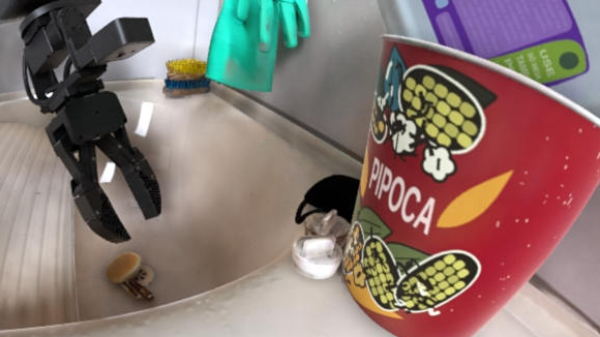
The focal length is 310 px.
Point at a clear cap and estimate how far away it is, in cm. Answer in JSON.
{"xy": [319, 256], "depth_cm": 22.1}
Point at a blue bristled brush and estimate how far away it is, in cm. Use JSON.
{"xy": [201, 85], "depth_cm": 67.3}
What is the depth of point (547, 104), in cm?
7.9
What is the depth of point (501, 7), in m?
0.09
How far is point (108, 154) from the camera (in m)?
0.34
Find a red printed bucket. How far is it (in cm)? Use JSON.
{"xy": [475, 135], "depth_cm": 10.3}
